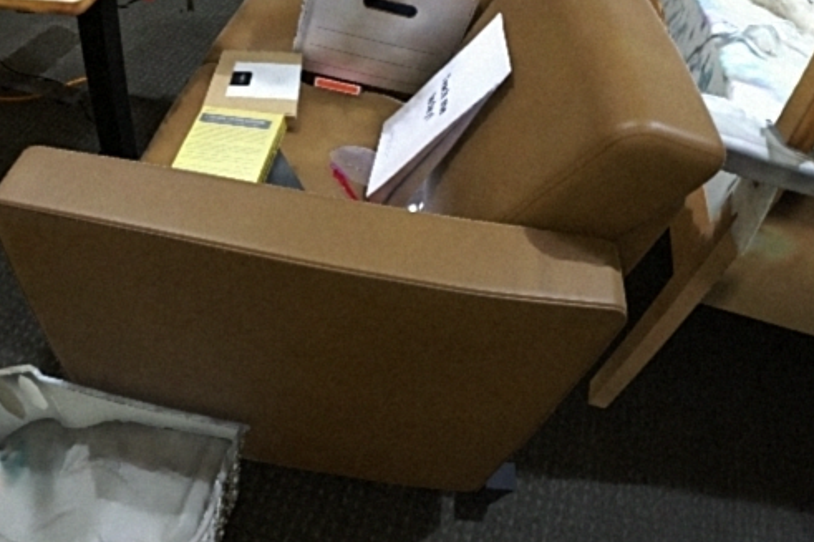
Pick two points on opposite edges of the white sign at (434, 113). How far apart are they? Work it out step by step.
Real size ≈ 32.8 cm
Edge pixels: (367, 197), (502, 30)
Size in pixels = √((502 - 367)² + (197 - 30)²) = 215 px
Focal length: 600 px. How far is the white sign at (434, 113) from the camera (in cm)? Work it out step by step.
Distance = focal length × real size / size in pixels = 600 × 32.8 / 215 = 91.5 cm
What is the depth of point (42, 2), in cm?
77.9
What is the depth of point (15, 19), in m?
2.057
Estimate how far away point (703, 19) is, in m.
1.247
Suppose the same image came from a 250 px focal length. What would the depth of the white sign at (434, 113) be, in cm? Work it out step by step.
Distance = focal length × real size / size in pixels = 250 × 32.8 / 215 = 38.1 cm
